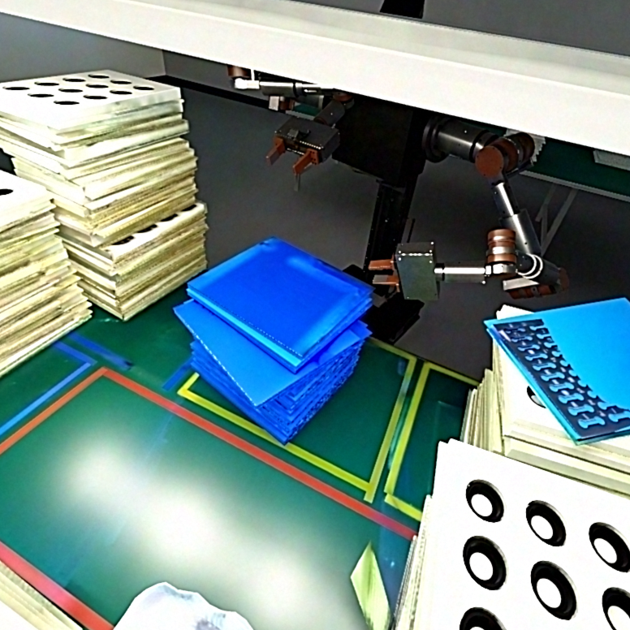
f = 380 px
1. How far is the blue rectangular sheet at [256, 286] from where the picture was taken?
approx. 87 centimeters
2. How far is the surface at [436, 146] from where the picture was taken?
approx. 108 centimeters
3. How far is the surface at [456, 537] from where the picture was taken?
approx. 43 centimeters
